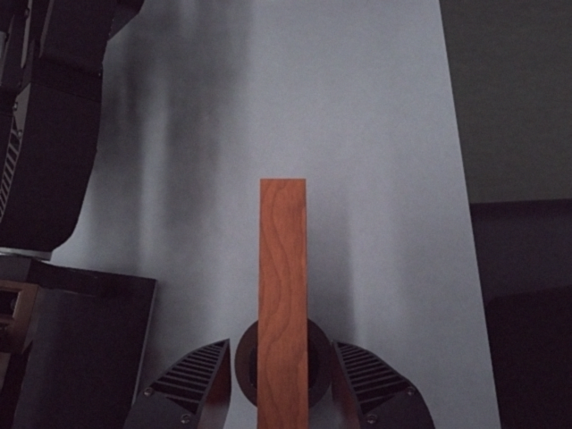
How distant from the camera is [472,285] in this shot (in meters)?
0.29

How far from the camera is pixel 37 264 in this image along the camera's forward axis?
0.21m

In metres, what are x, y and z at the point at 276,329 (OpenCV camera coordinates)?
(-0.004, 0.046, 0.199)

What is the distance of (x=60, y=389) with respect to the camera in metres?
0.28

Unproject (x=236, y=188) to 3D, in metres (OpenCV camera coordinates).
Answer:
(-0.031, -0.017, 0.310)

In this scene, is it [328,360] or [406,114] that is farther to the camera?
[406,114]

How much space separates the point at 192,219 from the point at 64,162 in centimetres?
12.0

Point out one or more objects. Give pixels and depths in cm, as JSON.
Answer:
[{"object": "wooden strip", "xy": [276, 264], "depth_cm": 20.5}]

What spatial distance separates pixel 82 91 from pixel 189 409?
0.13 meters

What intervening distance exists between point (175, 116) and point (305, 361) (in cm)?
19.3

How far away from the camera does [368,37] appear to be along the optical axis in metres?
0.34

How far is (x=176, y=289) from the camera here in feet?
0.97

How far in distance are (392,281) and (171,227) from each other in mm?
140

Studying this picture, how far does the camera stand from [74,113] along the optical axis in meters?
0.19

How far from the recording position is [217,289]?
0.29 meters

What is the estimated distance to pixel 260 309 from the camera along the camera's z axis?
20.1 centimetres

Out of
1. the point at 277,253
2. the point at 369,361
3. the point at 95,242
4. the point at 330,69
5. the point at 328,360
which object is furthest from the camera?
the point at 330,69

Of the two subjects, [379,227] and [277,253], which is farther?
[379,227]
